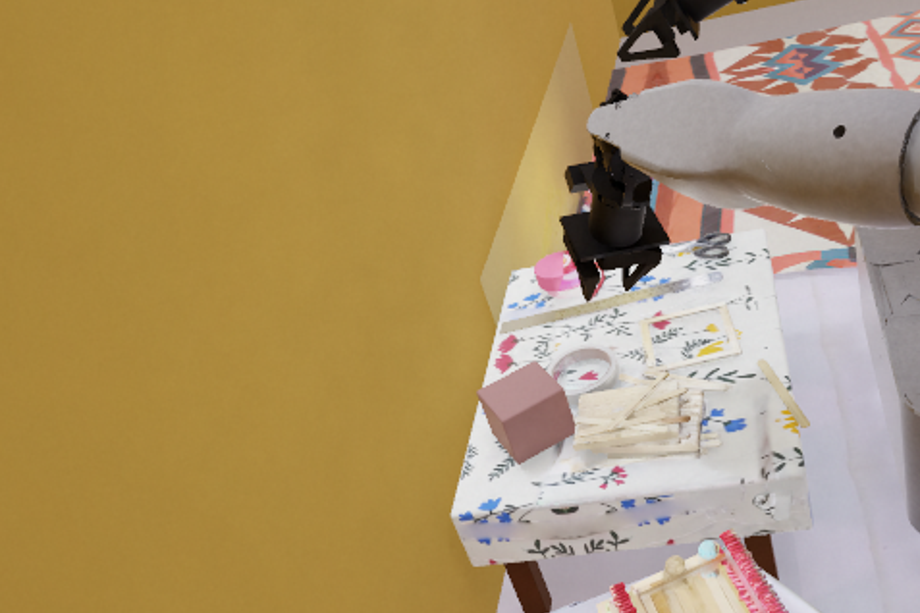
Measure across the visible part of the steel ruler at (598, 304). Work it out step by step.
Real size ≈ 32.3 cm
Opposite edges: (501, 328), (722, 275)
Apparent size = √((722 − 501)² + (328 − 275)²) = 227 px
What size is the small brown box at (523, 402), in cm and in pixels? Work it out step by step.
Real size ≈ 10.2 cm
Opposite edges: (508, 374), (548, 448)
Apparent size = √((548 − 508)² + (448 − 374)²) = 84 px
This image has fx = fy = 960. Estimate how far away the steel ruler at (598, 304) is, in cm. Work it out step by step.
Depth = focal length × real size / apparent size = 960 × 32.3 / 227 = 136.6 cm
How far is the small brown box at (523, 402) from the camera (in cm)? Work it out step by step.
Depth = focal length × real size / apparent size = 960 × 10.2 / 84 = 116.6 cm
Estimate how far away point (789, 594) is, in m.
0.820
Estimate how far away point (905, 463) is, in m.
1.071
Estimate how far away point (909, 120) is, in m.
0.680
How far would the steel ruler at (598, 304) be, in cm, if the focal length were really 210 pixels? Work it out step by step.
Depth = focal length × real size / apparent size = 210 × 32.3 / 227 = 29.9 cm
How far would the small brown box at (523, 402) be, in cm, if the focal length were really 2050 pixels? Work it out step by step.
Depth = focal length × real size / apparent size = 2050 × 10.2 / 84 = 248.9 cm
